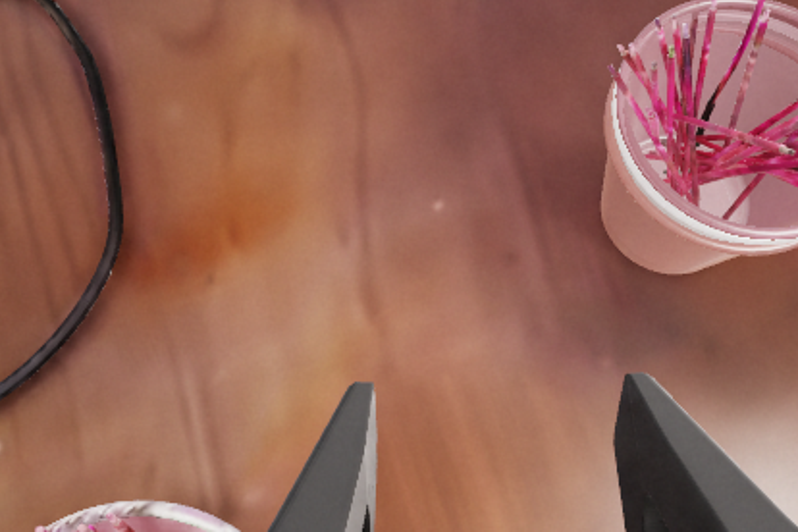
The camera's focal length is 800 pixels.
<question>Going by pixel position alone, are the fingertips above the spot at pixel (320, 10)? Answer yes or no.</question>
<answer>No.</answer>
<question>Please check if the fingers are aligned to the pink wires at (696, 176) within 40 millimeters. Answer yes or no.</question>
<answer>No</answer>
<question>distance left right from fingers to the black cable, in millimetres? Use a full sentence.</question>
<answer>To line the gripper up with the black cable, it needs to move 121 millimeters to the left.</answer>
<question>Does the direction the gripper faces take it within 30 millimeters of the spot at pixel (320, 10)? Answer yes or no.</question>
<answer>No</answer>
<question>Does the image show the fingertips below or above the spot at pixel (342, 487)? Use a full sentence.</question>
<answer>In the image, the fingertips are above the spot at pixel (342, 487).</answer>
